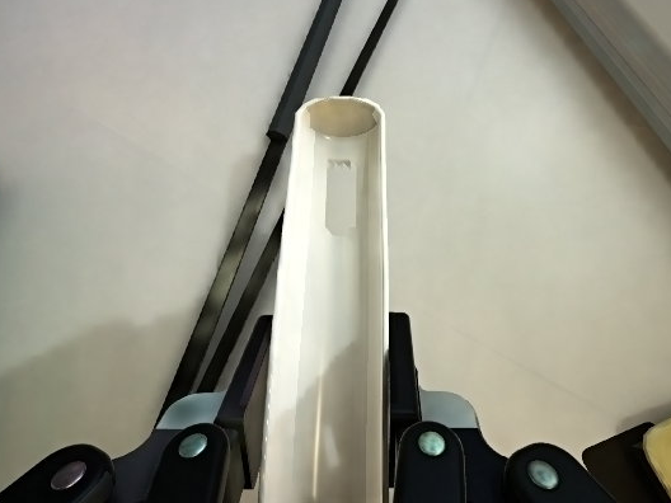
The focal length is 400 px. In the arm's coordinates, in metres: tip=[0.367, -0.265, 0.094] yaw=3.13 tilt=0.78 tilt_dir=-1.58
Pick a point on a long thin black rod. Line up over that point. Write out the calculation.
Long thin black rod: at (248, 224)
Spot straight below the gripper: (350, 359)
Gap right in the picture ~ -0.057 m
Gap up in the picture ~ 0.069 m
Picture right, in the arm's axes = (cos(yaw), sin(yaw)) = (cos(3.13), sin(3.13)) = (-1.000, 0.012)
Picture up, in the arm's axes = (-sin(yaw), cos(yaw)) = (-0.012, -1.000)
Move = gap right * picture right + gap up * picture up = -0.057 * (-1.000, 0.012) + 0.069 * (-0.012, -1.000) = (0.056, -0.070) m
Target = tip + move = (0.367, -0.265) + (0.056, -0.070) = (0.423, -0.335) m
Length of the move = sqrt(0.056**2 + (-0.070)**2) = 0.090 m
Lined up already (within 0.02 m)? 0.090 >= 0.02, so no
